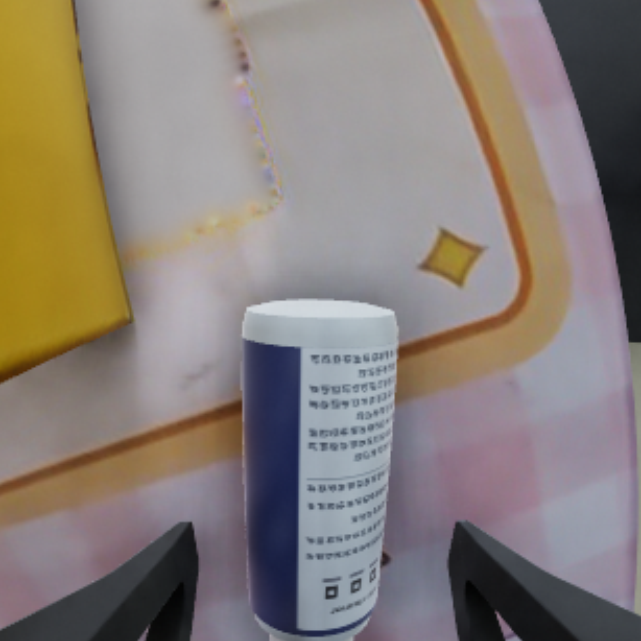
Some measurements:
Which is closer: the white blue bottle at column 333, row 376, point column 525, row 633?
Point column 525, row 633 is in front.

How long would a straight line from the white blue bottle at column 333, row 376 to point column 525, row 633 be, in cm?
About 5.6 centimetres, straight-line.

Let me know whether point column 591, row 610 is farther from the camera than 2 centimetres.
yes

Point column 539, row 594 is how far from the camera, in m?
Point column 539, row 594 sits about 0.068 metres away.

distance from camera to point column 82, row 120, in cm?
Somewhere near 10.7 centimetres.

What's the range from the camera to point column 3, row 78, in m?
Point column 3, row 78 sits about 0.072 metres away.

